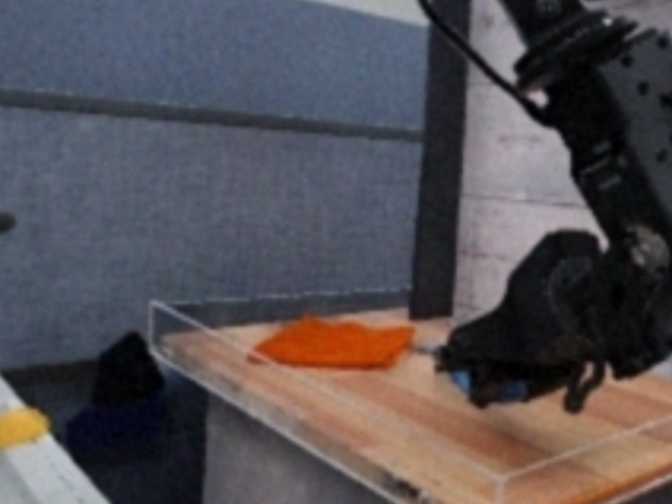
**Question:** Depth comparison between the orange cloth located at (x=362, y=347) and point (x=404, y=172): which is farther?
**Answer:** Point (x=404, y=172), by depth.

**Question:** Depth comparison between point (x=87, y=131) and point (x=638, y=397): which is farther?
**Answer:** Point (x=87, y=131), by depth.

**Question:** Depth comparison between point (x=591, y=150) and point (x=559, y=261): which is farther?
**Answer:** Point (x=559, y=261), by depth.

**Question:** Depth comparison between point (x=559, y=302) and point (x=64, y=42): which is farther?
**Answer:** Point (x=64, y=42), by depth.

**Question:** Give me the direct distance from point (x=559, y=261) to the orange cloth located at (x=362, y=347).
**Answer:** 10.6 inches or so.

